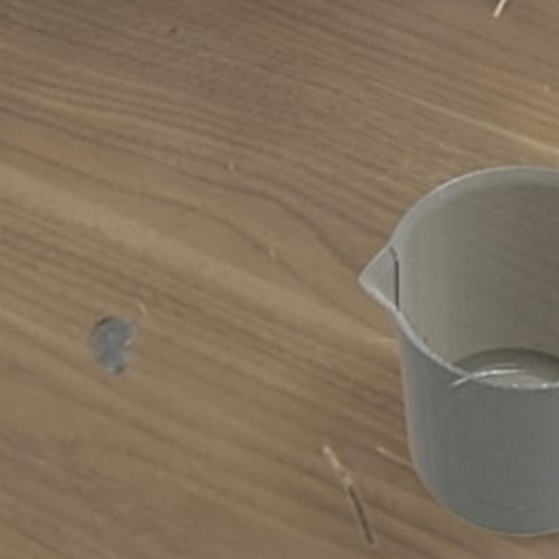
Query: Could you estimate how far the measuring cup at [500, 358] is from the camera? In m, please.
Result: 0.498 metres
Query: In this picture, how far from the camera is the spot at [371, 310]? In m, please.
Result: 0.521 metres
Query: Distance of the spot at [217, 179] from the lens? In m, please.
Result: 0.566 metres
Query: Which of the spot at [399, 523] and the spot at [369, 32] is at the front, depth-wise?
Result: The spot at [399, 523]
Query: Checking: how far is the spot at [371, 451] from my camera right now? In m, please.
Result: 0.487 metres
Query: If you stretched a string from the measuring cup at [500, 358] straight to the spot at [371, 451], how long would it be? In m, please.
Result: 0.054 metres
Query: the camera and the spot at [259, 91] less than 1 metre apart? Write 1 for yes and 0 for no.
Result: 1
